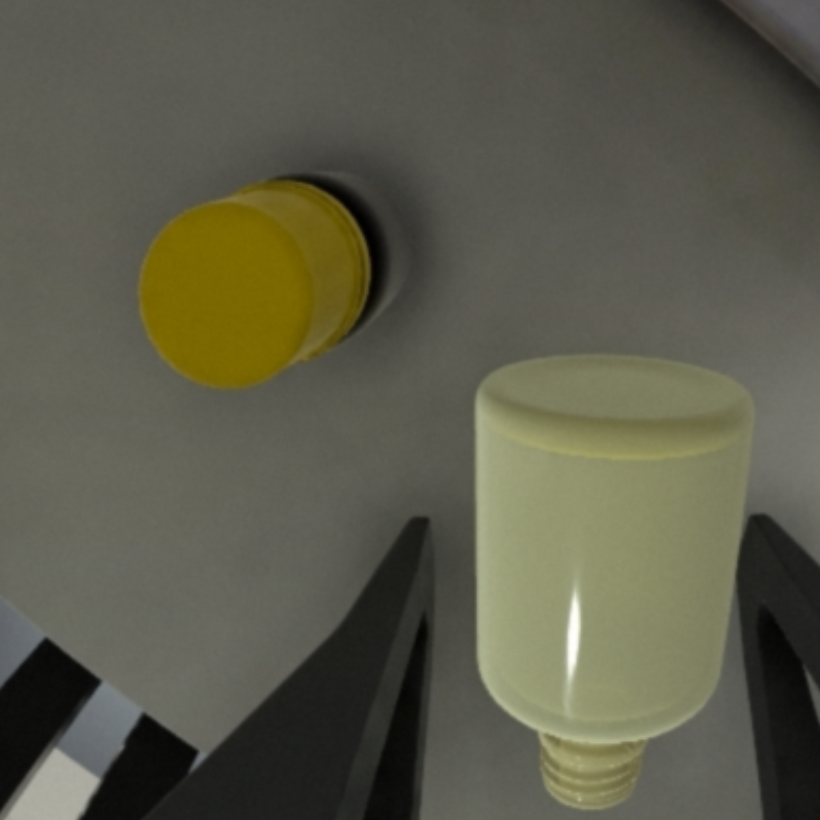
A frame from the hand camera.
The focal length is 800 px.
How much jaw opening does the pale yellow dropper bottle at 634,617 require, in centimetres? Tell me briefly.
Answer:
The estimated width of the pale yellow dropper bottle at 634,617 is 3.7 centimetres.
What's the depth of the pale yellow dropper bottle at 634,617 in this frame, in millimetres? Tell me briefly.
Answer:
In camera coordinates, the pale yellow dropper bottle at 634,617 has a depth of 103 millimetres.
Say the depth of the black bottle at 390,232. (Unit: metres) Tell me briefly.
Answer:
From the viewpoint of this photo, the black bottle at 390,232 is 0.108 metres away.
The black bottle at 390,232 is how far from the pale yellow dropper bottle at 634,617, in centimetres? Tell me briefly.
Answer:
Straight-line distance, the pale yellow dropper bottle at 634,617 to the black bottle at 390,232: 6.2 centimetres.
